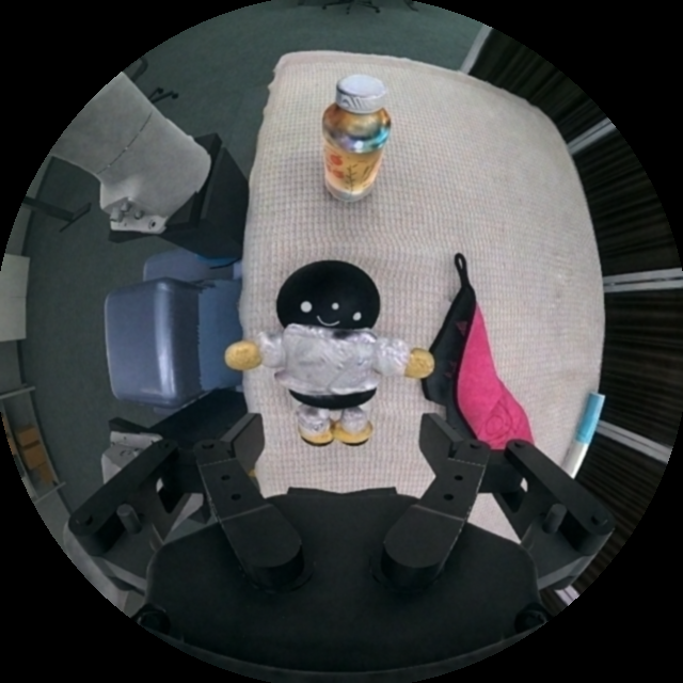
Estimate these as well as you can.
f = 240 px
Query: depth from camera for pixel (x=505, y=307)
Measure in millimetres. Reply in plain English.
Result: Looking through the camera, pixel (x=505, y=307) is about 297 millimetres away.
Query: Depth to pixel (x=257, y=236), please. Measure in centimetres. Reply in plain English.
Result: From the lens, pixel (x=257, y=236) is about 28.5 centimetres away.
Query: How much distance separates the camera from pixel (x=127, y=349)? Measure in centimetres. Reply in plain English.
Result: Looking through the camera, pixel (x=127, y=349) is about 27.5 centimetres away.
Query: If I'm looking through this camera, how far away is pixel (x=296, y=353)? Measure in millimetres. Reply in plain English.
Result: From the lens, pixel (x=296, y=353) is about 179 millimetres away.
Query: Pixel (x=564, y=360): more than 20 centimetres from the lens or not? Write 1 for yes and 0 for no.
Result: 1
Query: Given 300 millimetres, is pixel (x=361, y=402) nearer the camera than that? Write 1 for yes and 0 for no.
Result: 1
